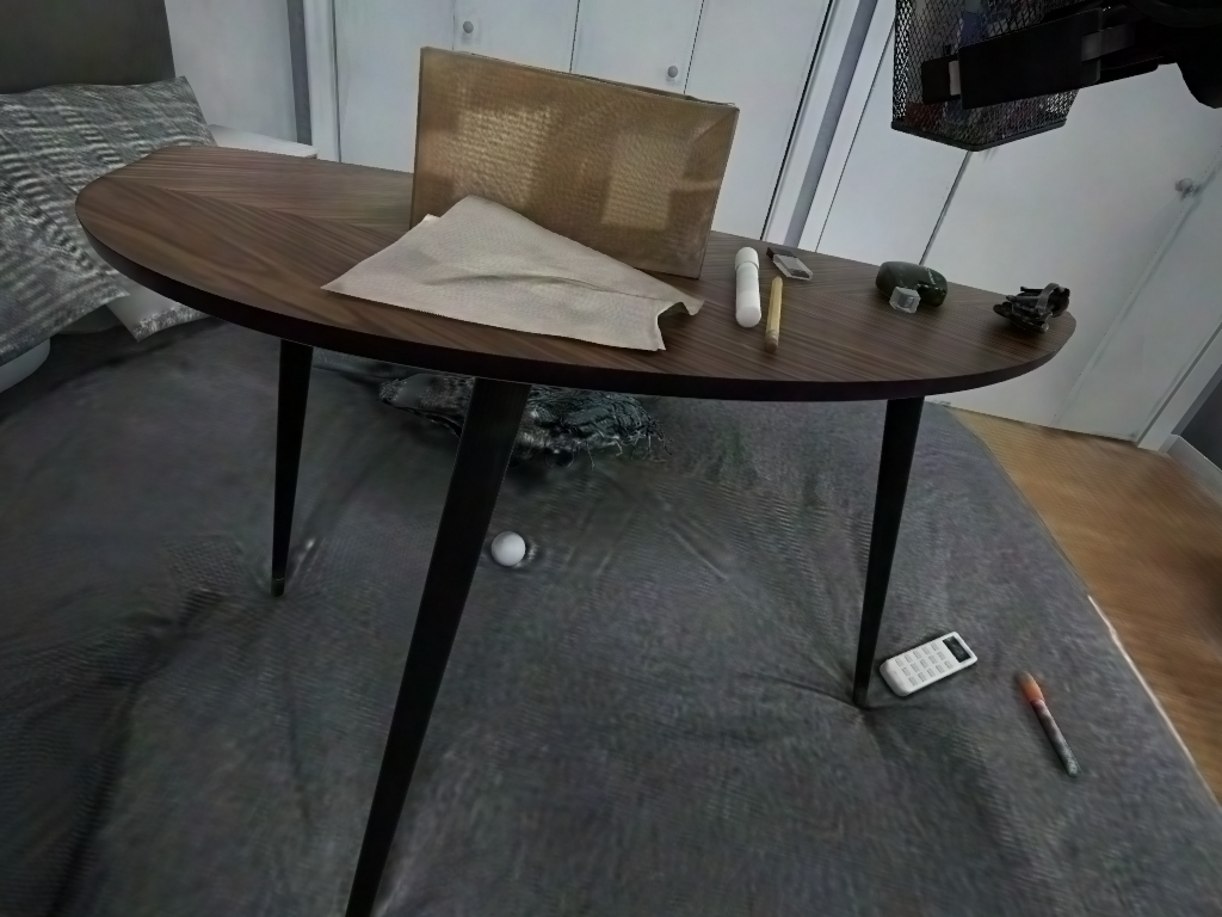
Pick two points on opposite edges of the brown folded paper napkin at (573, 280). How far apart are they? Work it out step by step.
Physical size ~ 17.6 cm
Endpoints: (396, 241), (699, 308)
Apparent size = sqrt((699 - 396)**2 + (308 - 241)**2) = 310 px
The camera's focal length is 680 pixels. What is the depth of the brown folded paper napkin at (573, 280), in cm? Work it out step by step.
Depth = focal length * physical size / apparent size = 680 * 17.6 / 310 = 38.6 cm
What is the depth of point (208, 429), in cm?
97.4
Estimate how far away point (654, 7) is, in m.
2.027
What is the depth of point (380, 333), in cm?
30.0
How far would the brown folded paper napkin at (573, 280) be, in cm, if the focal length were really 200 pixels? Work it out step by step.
Depth = focal length * physical size / apparent size = 200 * 17.6 / 310 = 11.4 cm
